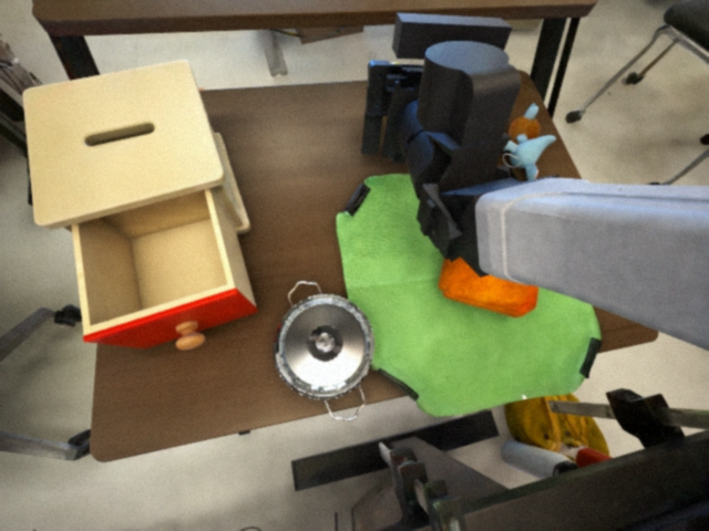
- Give me the depth of the wooden chest at pixel (155, 281). Tell me briefly.
- It's 340 mm away.
- Where along the depth axis is the silver cookware at pixel (306, 347), counting from the camera? Tell me briefly.
- Roughly 312 mm from the viewpoint.
- If I'm looking through this camera, how far away is the spot at pixel (73, 526)? Tell me briefly.
- About 808 mm from the camera.
- camera to the spot at pixel (227, 511) distance pls
Tell me briefly.
- About 849 mm from the camera.
- How far is the spot at pixel (180, 418) from me, looking through this camera? Tell me briefly.
- 311 mm from the camera.
- Which is nearer in depth, the spot at pixel (627, 90) or the spot at pixel (94, 453)? Tell me briefly.
- Should be the spot at pixel (94, 453).
- Camera distance of the spot at pixel (670, 456)? Tell me briefly.
- Estimated at 268 mm.
